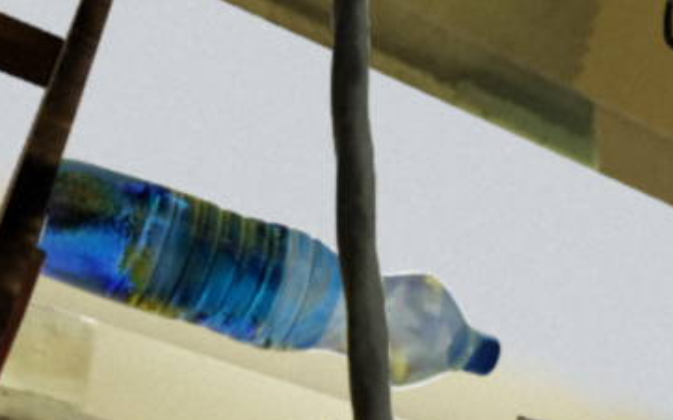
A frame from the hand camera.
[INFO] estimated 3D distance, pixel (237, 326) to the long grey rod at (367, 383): 0.286 m
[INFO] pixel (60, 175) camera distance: 0.542 m
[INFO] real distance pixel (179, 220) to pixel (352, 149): 0.248 m
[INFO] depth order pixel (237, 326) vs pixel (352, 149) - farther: pixel (237, 326)
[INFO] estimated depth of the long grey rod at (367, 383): 0.296 m
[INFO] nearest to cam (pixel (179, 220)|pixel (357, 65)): pixel (357, 65)
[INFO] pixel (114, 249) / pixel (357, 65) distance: 0.247 m
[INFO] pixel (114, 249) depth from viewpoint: 0.540 m
